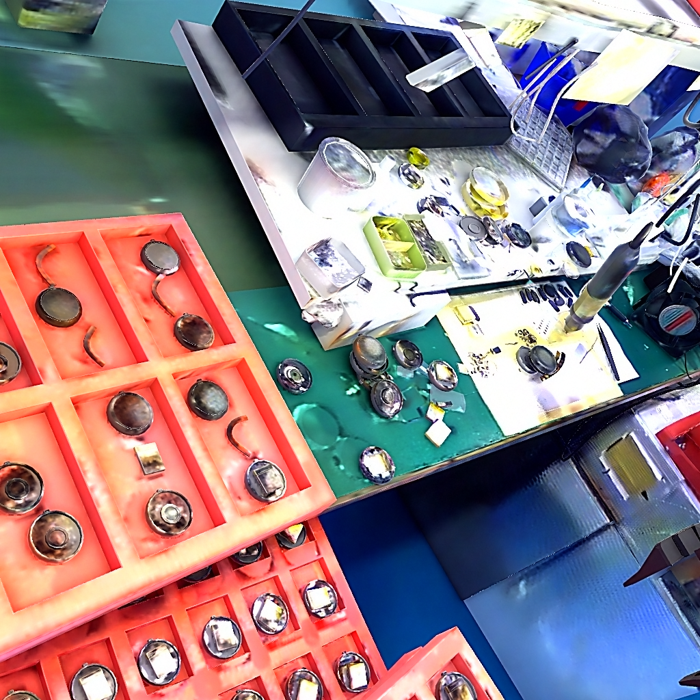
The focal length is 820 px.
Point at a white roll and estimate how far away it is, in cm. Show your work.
Location: (571, 221)
Edge pixels: (562, 203), (585, 230)
Size in pixels = sqrt((585 - 562)^2 + (230 - 203)^2) = 35 px
True size: about 5.3 cm
Depth = focal length * true size / size in pixels = 820 * 5.3 / 35 = 124.2 cm
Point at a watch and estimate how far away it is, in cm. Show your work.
Location: (376, 461)
Edge pixels: (362, 451), (391, 479)
Size in pixels = sqrt((391 - 362)^2 + (479 - 451)^2) = 40 px
True size: about 4.6 cm
Depth = focal length * true size / size in pixels = 820 * 4.6 / 40 = 94.3 cm
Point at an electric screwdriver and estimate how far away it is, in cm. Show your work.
Location: (594, 294)
Edge pixels: (598, 269), (619, 286)
Size in pixels = sqrt((619 - 598)^2 + (286 - 269)^2) = 27 px
True size: about 3.7 cm
Depth = focal length * true size / size in pixels = 820 * 3.7 / 27 = 112.4 cm
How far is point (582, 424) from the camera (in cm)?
157.9
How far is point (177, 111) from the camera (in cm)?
109.4
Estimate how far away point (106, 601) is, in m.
0.66
